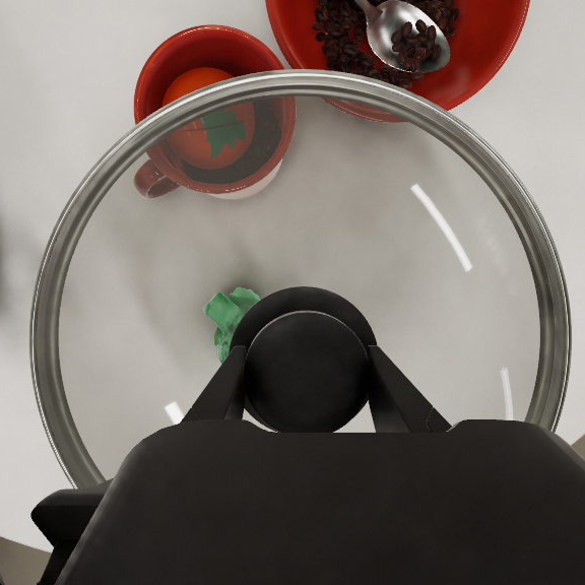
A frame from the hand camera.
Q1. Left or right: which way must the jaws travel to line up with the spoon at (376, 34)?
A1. Right

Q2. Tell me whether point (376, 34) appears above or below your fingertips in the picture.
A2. Above

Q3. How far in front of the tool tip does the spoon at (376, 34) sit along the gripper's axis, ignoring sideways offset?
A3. Approx. 9 inches

